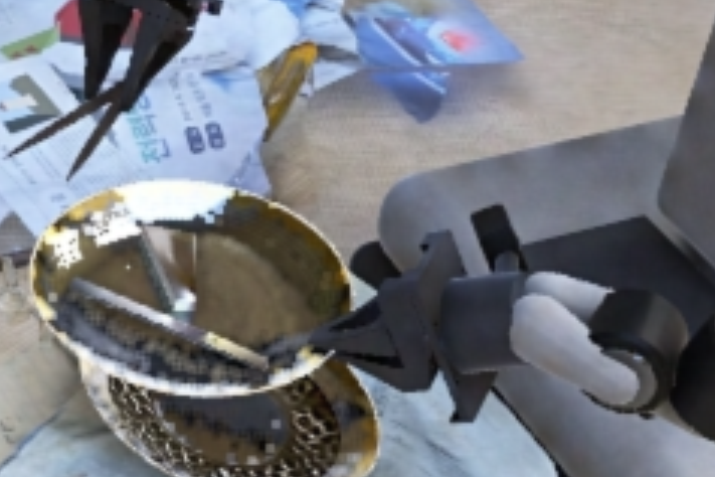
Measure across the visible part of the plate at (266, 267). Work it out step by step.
Real size ≈ 20.8 cm
Edges: (30, 288), (352, 288)
Size in pixels = 352 - 30 = 322 px
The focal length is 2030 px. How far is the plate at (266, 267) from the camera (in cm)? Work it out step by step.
Depth = focal length * real size / size in pixels = 2030 * 20.8 / 322 = 131.1 cm
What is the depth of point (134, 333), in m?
1.28
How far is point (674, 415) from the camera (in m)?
1.17
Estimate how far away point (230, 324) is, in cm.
129.5
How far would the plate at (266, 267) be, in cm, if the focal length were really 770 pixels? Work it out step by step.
Depth = focal length * real size / size in pixels = 770 * 20.8 / 322 = 49.7 cm
